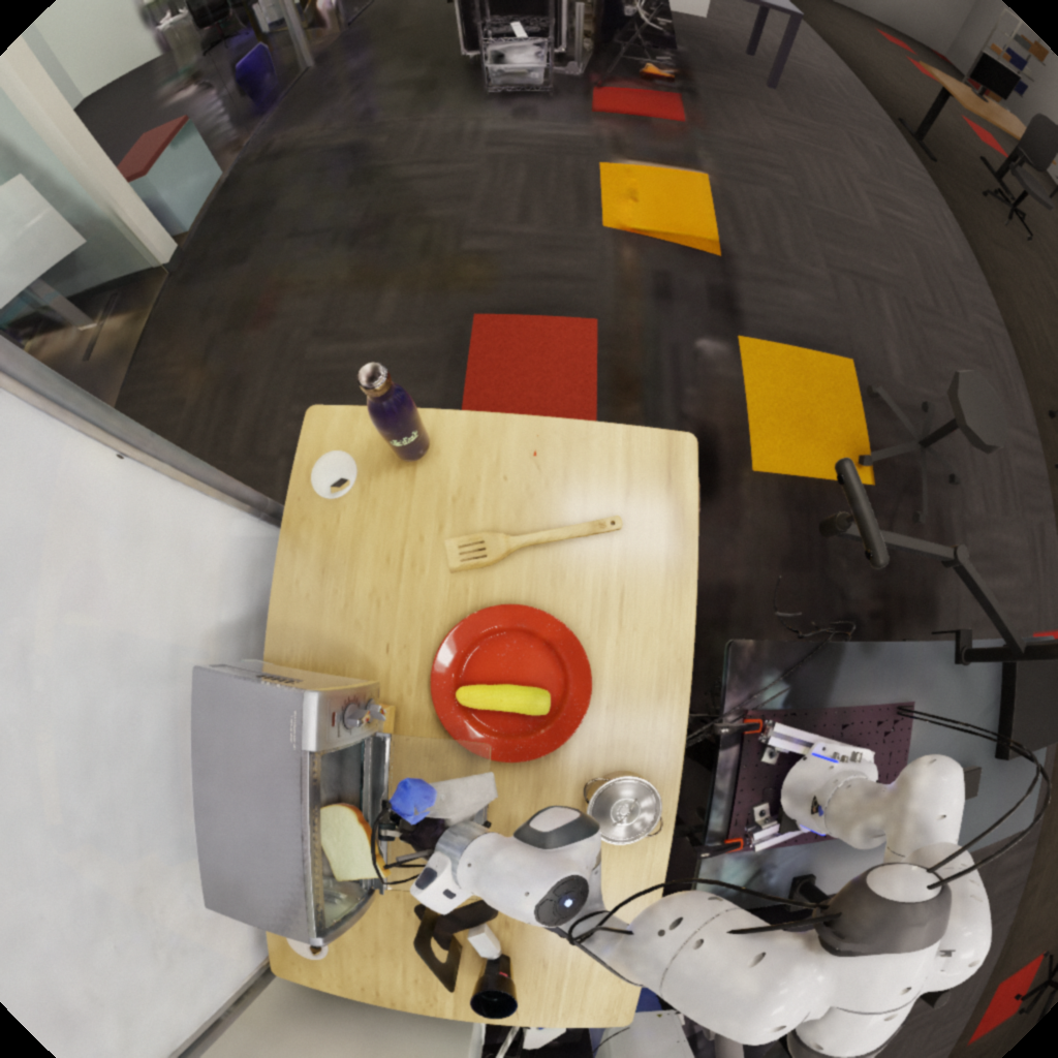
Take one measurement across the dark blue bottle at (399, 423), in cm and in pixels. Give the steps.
True span ≈ 7.0 cm
Opposite edges: (380, 435), (419, 412)
Span in the image = √((419 - 380)² + (435 - 412)²) = 45 px
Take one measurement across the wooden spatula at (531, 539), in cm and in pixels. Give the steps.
True span ≈ 29.9 cm
Opposite edges: (447, 556), (621, 521)
Span in the image = √((621 - 447)² + (556 - 521)²) = 177 px
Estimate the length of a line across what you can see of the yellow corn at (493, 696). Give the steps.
True span ≈ 15.0 cm
Opposite edges: (455, 692), (550, 703)
Span in the image = √((550 - 455)² + (703 - 692)²) = 96 px
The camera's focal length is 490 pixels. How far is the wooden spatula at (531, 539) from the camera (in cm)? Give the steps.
Distance from the camera = focal length · true span / span in the image = 490 · 29.9 / 177 = 82.8 cm
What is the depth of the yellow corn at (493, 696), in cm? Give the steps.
Distance from the camera = focal length · true span / span in the image = 490 · 15.0 / 96 = 76.6 cm
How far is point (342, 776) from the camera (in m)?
0.659
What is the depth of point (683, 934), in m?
0.289
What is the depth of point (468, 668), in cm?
77.0
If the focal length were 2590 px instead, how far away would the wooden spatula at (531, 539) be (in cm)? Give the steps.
Distance from the camera = focal length · true span / span in the image = 2590 · 29.9 / 177 = 437.5 cm
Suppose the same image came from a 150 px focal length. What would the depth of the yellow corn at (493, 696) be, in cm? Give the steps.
Distance from the camera = focal length · true span / span in the image = 150 · 15.0 / 96 = 23.4 cm
